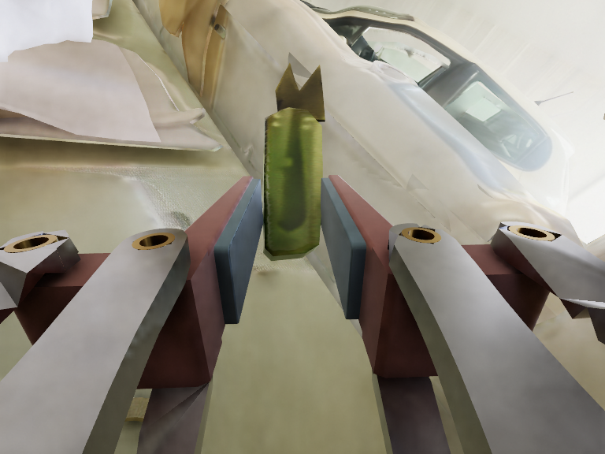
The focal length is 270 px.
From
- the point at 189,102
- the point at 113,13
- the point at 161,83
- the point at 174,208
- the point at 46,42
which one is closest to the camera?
the point at 46,42

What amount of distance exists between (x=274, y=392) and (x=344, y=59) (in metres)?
0.34

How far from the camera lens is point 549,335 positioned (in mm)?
186

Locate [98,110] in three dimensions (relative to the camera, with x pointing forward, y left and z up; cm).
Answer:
(24.2, 18.4, 10.4)

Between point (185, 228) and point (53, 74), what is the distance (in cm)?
20.1

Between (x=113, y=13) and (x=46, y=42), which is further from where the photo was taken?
(x=113, y=13)

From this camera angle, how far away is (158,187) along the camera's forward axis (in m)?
0.25

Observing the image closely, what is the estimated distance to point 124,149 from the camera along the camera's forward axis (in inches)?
10.20

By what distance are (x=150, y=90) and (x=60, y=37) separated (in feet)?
0.49

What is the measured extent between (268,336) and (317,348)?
0.04 meters

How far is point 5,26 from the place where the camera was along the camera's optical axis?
142 millimetres

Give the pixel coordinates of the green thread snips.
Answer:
(304, 112)

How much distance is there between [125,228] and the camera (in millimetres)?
207

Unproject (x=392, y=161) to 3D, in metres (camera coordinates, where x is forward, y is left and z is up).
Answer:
(0.222, -0.074, 0.054)

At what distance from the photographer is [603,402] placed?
0.17 metres

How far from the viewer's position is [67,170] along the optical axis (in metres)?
0.22

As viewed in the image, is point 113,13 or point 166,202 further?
point 113,13

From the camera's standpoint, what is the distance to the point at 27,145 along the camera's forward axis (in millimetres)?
215
